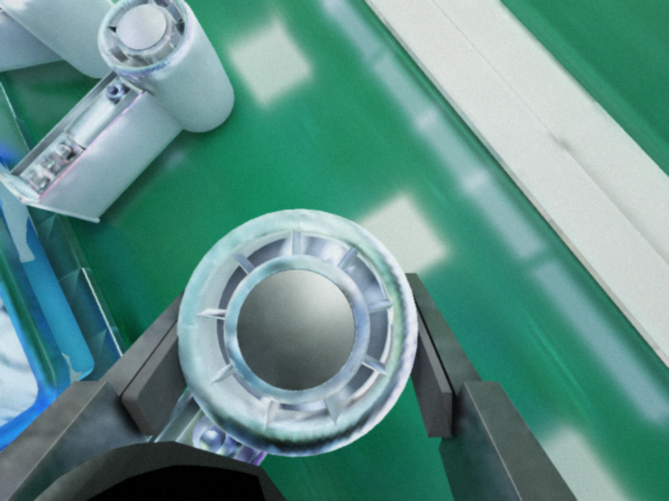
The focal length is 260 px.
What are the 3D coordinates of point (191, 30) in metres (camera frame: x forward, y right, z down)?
(0.152, -0.083, -0.128)

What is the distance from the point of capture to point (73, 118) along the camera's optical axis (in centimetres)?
16.6

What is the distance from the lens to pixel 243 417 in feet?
0.207

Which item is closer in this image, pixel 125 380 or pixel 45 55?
pixel 125 380

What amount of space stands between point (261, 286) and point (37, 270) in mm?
214

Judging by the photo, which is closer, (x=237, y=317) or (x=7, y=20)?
(x=237, y=317)

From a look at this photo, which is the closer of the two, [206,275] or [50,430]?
[50,430]

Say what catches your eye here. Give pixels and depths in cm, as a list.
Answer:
- handheld fan [261,315]: 6.3 cm

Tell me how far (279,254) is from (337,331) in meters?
0.029

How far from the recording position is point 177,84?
0.161 metres

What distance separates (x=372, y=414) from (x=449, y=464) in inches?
0.69

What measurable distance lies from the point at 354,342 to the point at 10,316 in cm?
19.6

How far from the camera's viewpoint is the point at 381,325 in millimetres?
74

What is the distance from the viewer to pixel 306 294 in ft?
0.208

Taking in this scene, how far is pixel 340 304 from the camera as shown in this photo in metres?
0.063

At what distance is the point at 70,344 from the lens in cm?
16.7

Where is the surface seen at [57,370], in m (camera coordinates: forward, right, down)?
(0.137, -0.145, 0.063)

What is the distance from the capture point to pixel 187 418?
0.254 ft
